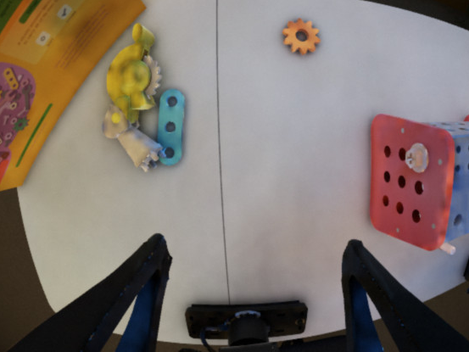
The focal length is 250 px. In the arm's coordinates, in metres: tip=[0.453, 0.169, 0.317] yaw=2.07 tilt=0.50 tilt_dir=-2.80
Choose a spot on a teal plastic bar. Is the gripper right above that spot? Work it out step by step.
Teal plastic bar: pixel (175, 115)
Spot straight below the gripper: (241, 165)
Gap right in the image ≈ -0.090 m
Gap up in the image ≈ 0.066 m
Image right, in the arm's axes = (cos(yaw), sin(yaw)) = (cos(2.07), sin(2.07)) = (-0.479, 0.878)
Image up, in the arm's axes = (-sin(yaw), cos(yaw)) = (-0.878, -0.479)
Move = gap right × image right + gap up × image up = -0.090 × (-0.479, 0.878) + 0.066 × (-0.878, -0.479) = (-0.015, -0.111) m
New position = tip + move = (0.453, 0.169) + (-0.015, -0.111) = (0.438, 0.058) m
Distance to move = √((-0.015)² + (-0.111)²) = 0.112 m
Lined up (within 0.02 m)? 0.112 ≥ 0.02, so no
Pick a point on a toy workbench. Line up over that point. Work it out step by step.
Toy workbench: pixel (458, 155)
Spot straight below the gripper: (241, 165)
Gap right in the image ≈ 0.220 m
Gap up in the image ≈ 0.032 m
Image right, in the arm's axes = (cos(yaw), sin(yaw)) = (cos(2.07), sin(2.07)) = (-0.479, 0.878)
Image up, in the arm's axes = (-sin(yaw), cos(yaw)) = (-0.878, -0.479)
Move = gap right × image right + gap up × image up = 0.220 × (-0.479, 0.878) + 0.032 × (-0.878, -0.479) = (-0.133, 0.178) m
New position = tip + move = (0.453, 0.169) + (-0.133, 0.178) = (0.320, 0.347) m
Distance to move = √((-0.133)² + 0.178²) = 0.222 m
Already lined up (within 0.02 m)? 0.222 ≥ 0.02, so no
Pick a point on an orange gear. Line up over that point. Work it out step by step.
Orange gear: pixel (308, 44)
Spot straight below the gripper: (241, 165)
Gap right in the image ≈ 0.089 m
Gap up in the image ≈ 0.174 m
Image right, in the arm's axes = (cos(yaw), sin(yaw)) = (cos(2.07), sin(2.07)) = (-0.479, 0.878)
Image up, in the arm's axes = (-sin(yaw), cos(yaw)) = (-0.878, -0.479)
Move = gap right × image right + gap up × image up = 0.089 × (-0.479, 0.878) + 0.174 × (-0.878, -0.479) = (-0.195, -0.005) m
New position = tip + move = (0.453, 0.169) + (-0.195, -0.005) = (0.258, 0.164) m
Distance to move = √((-0.195)² + (-0.005)²) = 0.195 m
Already lined up (within 0.02 m)? 0.195 ≥ 0.02, so no
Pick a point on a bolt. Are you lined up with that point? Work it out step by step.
Bolt: pixel (418, 151)
Spot straight below the gripper: (241, 165)
Gap right in the image ≈ 0.188 m
Gap up in the image ≈ 0.034 m
Image right, in the arm's axes = (cos(yaw), sin(yaw)) = (cos(2.07), sin(2.07)) = (-0.479, 0.878)
Image up, in the arm's axes = (-sin(yaw), cos(yaw)) = (-0.878, -0.479)
Move = gap right × image right + gap up × image up = 0.188 × (-0.479, 0.878) + 0.034 × (-0.878, -0.479) = (-0.120, 0.149) m
New position = tip + move = (0.453, 0.169) + (-0.120, 0.149) = (0.333, 0.318) m
Distance to move = √((-0.120)² + 0.149²) = 0.191 m
Lined up (within 0.02 m)? 0.191 ≥ 0.02, so no
